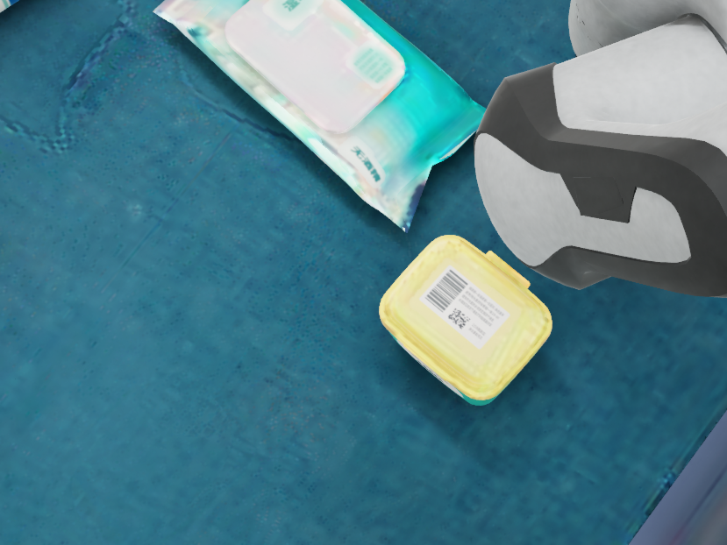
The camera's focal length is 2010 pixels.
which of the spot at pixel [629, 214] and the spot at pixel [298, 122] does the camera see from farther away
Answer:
the spot at pixel [298, 122]
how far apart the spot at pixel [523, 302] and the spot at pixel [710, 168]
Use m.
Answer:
0.479 m
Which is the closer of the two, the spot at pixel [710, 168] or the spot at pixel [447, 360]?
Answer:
the spot at pixel [710, 168]
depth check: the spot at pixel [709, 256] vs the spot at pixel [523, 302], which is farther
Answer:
the spot at pixel [523, 302]
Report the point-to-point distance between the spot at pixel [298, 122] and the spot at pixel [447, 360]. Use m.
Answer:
0.188 m
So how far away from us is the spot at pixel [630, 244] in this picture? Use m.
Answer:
0.776 m
